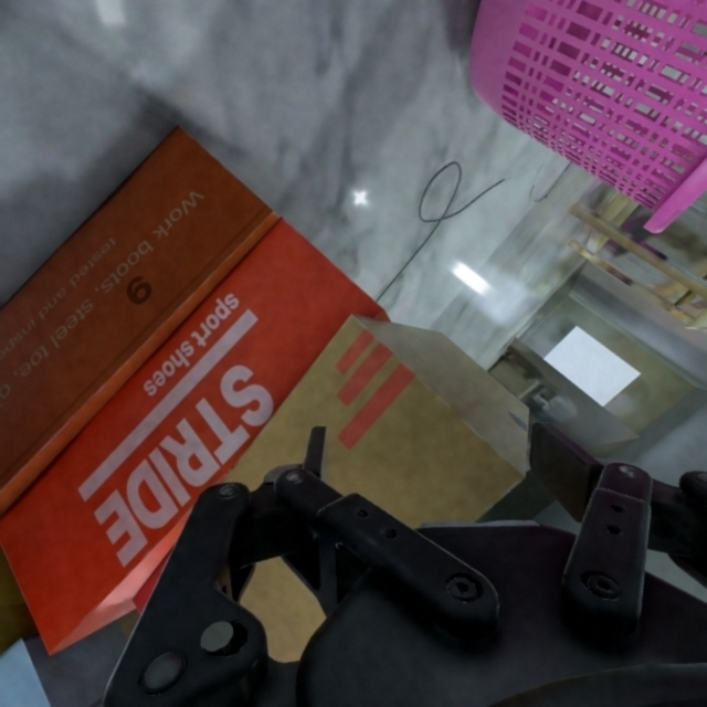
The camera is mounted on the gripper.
front-most of the spot at pixel 93,35, the pink plastic waste basket at 546,44 - the spot at pixel 93,35
the orange shoe box at 259,355 depth from viewpoint - 9.8 inches
the spot at pixel 559,489 distance from viewpoint - 5.3 inches
the spot at pixel 421,352 camera distance - 9.4 inches
the spot at pixel 33,347 rearward offset from the spot at pixel 86,53 - 1.9 inches
camera-to-spot at pixel 483,647 distance - 2.4 inches
the spot at pixel 140,388 range from camera - 10.6 inches
d(the orange shoe box at 259,355, the pink plastic waste basket at 546,44) - 17.8 inches
